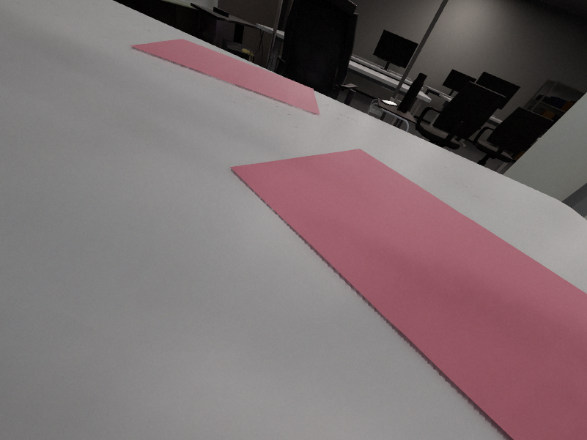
distance to the pink paper sheet located at [461, 278] minus distance to the point at [23, 266] ... 8.0 centimetres
camera depth of the point at [111, 63] ... 27.5 centimetres
the point at [215, 366]/the point at [120, 144] closer to camera ... the point at [215, 366]
nearer the camera, the point at [265, 148] or the point at [66, 281] ... the point at [66, 281]
the point at [525, 381] ↔ the pink paper sheet located at [461, 278] distance ... 6.5 centimetres
the point at [525, 381] depth ... 12.0 centimetres
